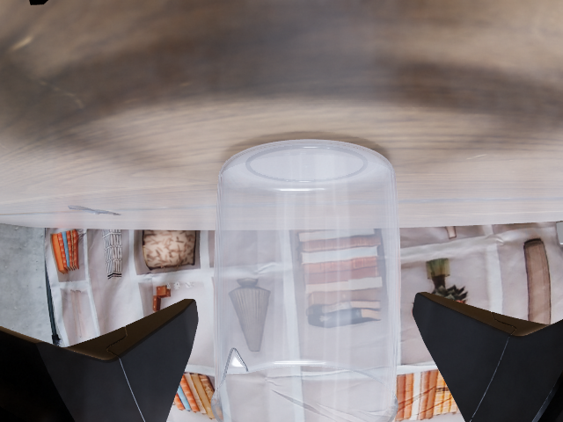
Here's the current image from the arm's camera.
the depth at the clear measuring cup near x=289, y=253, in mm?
74 mm.
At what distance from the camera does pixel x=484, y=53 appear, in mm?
38 mm.
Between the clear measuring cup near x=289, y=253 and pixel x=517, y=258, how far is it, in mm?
513 mm.
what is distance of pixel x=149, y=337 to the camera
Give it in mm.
66 mm.
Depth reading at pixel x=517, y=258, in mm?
377 mm.
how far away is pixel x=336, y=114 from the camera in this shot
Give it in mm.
69 mm.
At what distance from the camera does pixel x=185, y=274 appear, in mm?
514 mm.
